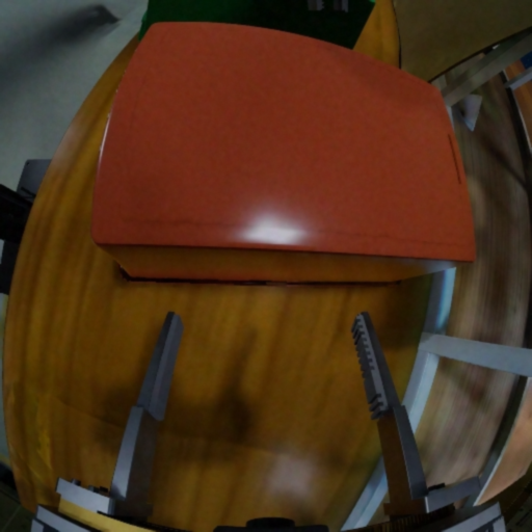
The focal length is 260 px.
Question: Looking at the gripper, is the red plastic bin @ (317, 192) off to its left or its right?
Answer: To line up with the red plastic bin @ (317, 192), the gripper must shift right.

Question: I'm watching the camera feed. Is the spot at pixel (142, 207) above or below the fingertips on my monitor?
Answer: The spot at pixel (142, 207) appears above the fingertips in the image.

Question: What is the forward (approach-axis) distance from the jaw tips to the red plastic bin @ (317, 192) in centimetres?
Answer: The remaining forward travel before the fingers are even with the red plastic bin @ (317, 192) is 5.3 centimetres.

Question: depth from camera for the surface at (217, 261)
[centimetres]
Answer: In camera coordinates, the surface at (217, 261) has a depth of 16.4 centimetres.

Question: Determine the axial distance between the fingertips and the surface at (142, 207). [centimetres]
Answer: Only counting the approach direction, the surface at (142, 207) is forward of the fingertip plane by 3.0 centimetres.

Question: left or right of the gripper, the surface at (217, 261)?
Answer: To center on the surface at (217, 261), the arm must translate left.

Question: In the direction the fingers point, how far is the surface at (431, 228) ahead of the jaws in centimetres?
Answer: In the gripper's forward direction, the gap from the tips to the surface at (431, 228) measures 5.8 centimetres.

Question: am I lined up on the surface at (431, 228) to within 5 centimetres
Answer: No

